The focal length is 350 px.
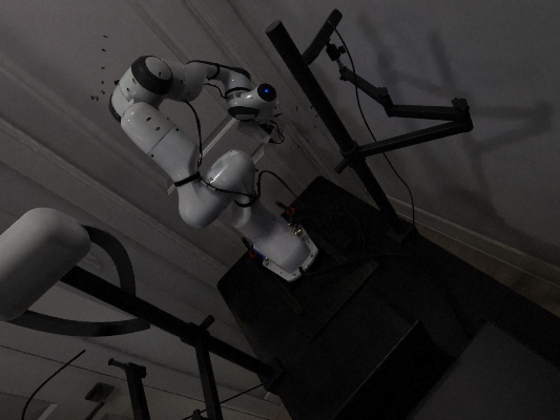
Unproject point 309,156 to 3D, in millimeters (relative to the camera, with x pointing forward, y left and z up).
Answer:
(1919, -164, 290)

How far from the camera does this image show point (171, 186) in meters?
1.606

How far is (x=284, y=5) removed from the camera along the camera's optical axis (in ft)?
3.919

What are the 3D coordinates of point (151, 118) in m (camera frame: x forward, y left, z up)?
(0.888, 0.314, 0.227)

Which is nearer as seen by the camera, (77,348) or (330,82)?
(77,348)

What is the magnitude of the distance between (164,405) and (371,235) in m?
1.076

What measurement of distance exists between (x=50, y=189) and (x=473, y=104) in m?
1.378

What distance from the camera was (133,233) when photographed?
4.832 ft

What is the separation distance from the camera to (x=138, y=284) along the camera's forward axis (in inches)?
59.85

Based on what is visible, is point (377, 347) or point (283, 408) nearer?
point (377, 347)

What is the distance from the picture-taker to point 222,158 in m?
0.979

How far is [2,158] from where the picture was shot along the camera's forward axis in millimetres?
1170

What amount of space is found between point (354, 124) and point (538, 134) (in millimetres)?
794

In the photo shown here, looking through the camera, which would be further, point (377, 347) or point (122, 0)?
point (122, 0)

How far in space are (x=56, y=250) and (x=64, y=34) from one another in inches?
40.63

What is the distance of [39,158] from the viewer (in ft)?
4.000

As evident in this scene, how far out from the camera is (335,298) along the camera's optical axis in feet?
3.340
